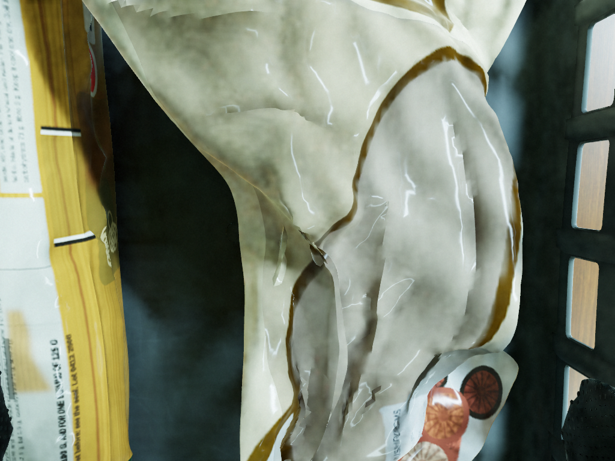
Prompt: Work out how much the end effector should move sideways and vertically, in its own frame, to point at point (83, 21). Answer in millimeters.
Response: 61 millimetres left, 66 millimetres up

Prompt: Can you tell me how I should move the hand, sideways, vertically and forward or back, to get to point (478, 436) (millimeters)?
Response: 58 millimetres right, 56 millimetres down, 44 millimetres forward

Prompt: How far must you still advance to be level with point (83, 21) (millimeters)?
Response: 81 millimetres

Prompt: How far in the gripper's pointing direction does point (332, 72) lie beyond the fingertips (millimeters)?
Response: 46 millimetres

